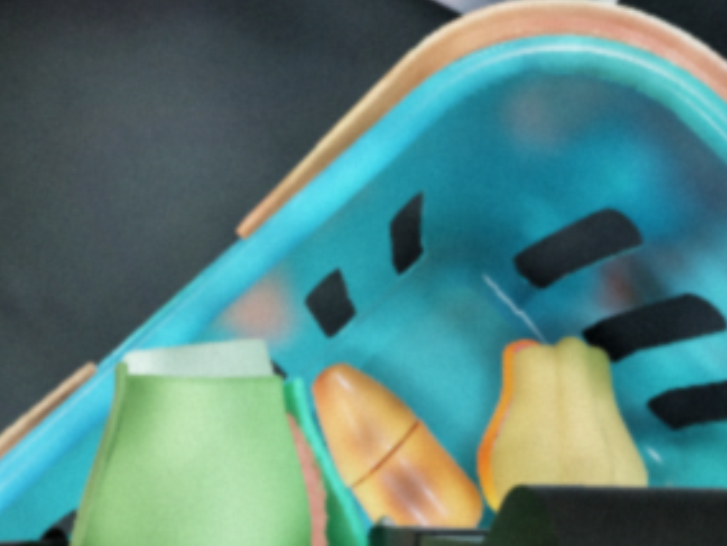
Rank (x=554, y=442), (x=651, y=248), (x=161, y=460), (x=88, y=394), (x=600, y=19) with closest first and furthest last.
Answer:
(x=161, y=460) → (x=88, y=394) → (x=600, y=19) → (x=651, y=248) → (x=554, y=442)

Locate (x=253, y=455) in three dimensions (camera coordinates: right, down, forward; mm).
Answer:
(-15, 25, 125)

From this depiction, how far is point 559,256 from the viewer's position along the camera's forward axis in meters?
0.330

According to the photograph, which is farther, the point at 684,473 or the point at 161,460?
the point at 684,473

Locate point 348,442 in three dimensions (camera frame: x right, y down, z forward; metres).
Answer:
(-0.005, 0.054, 0.288)

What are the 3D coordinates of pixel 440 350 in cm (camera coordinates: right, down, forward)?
(2.7, 2.7, 32.1)

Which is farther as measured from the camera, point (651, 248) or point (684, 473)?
point (684, 473)

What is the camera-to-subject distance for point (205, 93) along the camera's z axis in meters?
0.327

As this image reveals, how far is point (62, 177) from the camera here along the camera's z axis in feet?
1.050

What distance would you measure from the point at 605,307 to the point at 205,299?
0.154 meters

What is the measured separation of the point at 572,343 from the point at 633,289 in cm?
2.8

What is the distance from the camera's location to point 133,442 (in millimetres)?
126

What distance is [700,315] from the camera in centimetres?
33.1

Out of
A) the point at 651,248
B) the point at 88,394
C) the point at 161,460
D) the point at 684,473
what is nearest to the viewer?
the point at 161,460

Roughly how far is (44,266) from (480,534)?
241 millimetres

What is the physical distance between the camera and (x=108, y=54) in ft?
1.068

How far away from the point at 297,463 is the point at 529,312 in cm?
20.5

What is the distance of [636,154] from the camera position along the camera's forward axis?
22.4 cm

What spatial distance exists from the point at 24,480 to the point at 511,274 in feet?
0.621

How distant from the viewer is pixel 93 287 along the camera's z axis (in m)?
0.317

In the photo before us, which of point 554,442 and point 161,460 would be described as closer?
point 161,460

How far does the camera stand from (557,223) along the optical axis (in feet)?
0.917

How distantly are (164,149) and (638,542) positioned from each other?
27.5 centimetres
